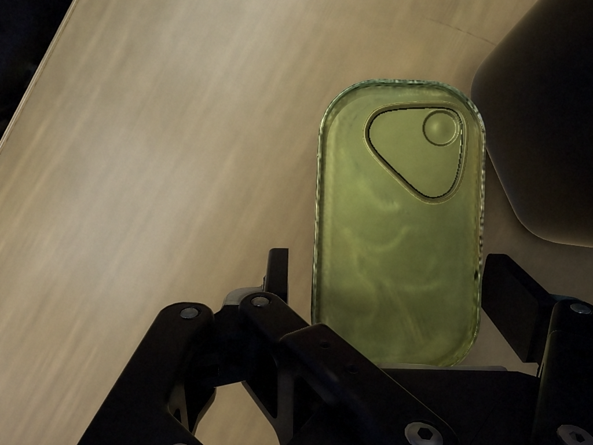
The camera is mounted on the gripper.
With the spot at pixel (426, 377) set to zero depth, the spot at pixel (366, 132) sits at 5 cm.
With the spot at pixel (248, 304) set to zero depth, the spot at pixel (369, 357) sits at 3 cm.
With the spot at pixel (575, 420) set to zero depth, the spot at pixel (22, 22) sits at 99 cm.
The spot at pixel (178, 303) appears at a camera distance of 11 cm.
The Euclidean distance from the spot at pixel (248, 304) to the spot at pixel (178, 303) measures 2 cm.
